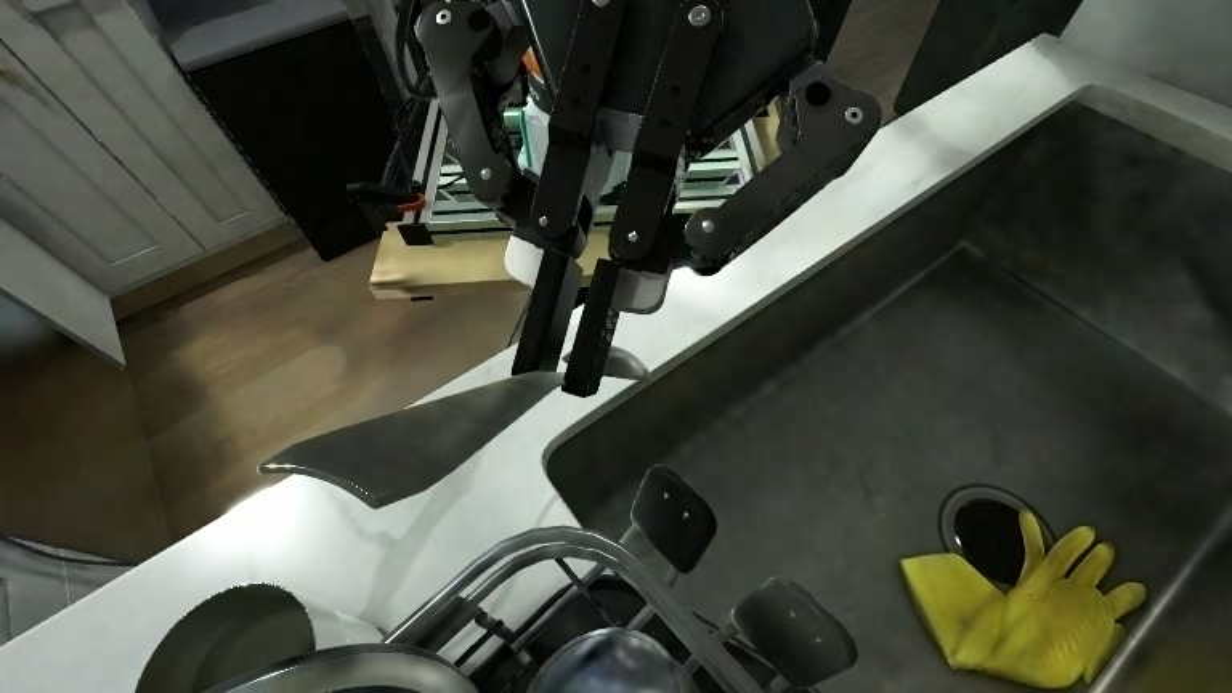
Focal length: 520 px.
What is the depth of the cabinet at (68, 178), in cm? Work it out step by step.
Actual span ~ 29.3 cm
Opposite edges: (17, 229), (104, 144)
Span in the image = sqrt((104 - 17)**2 + (229 - 144)**2) = 122 px
Depth = focal length * actual span / span in the image = 520 * 29.3 / 122 = 124.9 cm
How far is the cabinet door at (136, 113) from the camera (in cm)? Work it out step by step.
Actual span ~ 25.1 cm
Opposite edges: (104, 145), (179, 72)
Span in the image = sqrt((179 - 104)**2 + (145 - 72)**2) = 105 px
Depth = focal length * actual span / span in the image = 520 * 25.1 / 105 = 124.3 cm
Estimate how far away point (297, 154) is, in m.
1.446
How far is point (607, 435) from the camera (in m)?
0.430
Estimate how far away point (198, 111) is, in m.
1.304
